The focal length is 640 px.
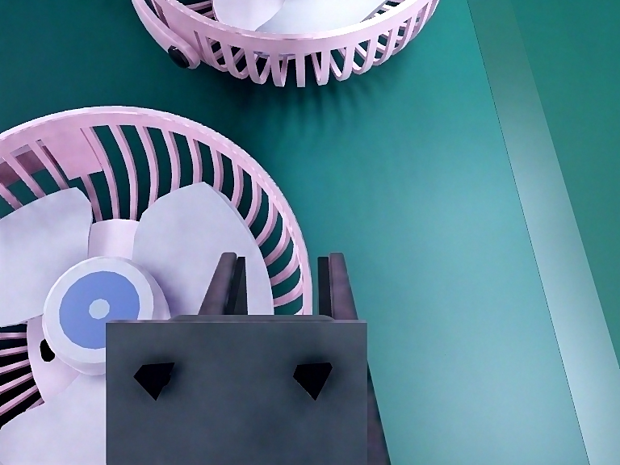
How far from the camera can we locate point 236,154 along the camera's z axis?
24.2 cm

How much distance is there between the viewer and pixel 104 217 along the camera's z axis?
0.31 metres

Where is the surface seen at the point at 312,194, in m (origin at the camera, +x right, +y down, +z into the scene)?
(0.001, -0.018, 0.314)

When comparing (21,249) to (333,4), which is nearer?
(21,249)

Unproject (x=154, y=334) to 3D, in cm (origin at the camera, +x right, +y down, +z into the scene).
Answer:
(-1.6, 1.1, 6.6)

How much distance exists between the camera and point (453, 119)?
0.33 m

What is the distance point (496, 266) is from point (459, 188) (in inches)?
1.69

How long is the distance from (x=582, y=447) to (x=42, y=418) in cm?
21.7

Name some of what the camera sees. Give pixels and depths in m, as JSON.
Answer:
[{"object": "pink fan", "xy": [67, 350], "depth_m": 0.229}]

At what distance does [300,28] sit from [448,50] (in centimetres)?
9.3

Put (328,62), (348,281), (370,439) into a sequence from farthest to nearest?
(328,62) > (348,281) > (370,439)

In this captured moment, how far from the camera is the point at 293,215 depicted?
232 mm

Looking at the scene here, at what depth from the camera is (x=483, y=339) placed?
28.7cm

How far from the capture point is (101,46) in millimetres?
349

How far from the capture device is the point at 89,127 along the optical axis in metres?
0.26

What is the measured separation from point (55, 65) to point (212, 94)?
0.288ft

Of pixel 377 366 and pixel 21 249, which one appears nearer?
pixel 21 249

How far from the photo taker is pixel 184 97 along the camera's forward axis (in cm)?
33.6
